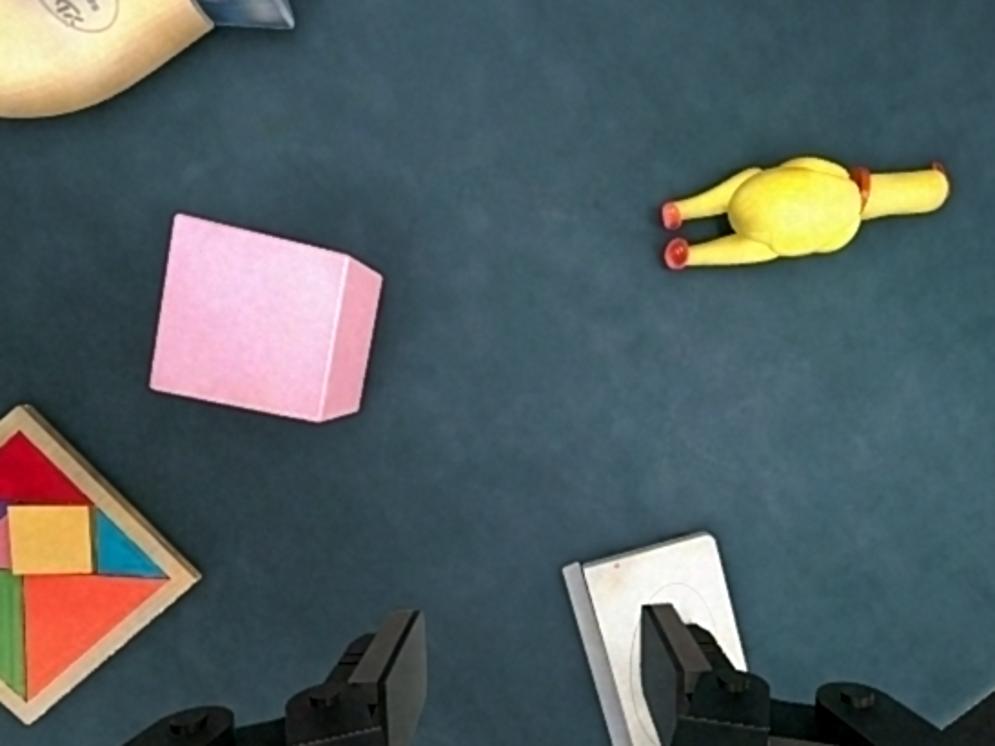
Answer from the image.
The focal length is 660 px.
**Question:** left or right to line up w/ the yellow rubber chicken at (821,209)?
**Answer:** right

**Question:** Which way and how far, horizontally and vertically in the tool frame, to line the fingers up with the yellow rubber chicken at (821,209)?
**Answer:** right: 137 mm / up: 137 mm

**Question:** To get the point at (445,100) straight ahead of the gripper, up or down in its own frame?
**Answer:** up

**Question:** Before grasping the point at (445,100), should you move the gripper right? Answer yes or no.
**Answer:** no

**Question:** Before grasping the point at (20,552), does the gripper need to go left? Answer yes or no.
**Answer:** yes

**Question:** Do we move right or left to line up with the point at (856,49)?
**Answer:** right

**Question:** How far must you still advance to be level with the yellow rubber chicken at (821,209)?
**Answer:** 178 mm

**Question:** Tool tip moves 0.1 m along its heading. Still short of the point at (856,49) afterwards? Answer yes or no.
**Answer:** yes

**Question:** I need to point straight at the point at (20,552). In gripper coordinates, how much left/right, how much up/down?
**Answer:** left: 257 mm / down: 29 mm

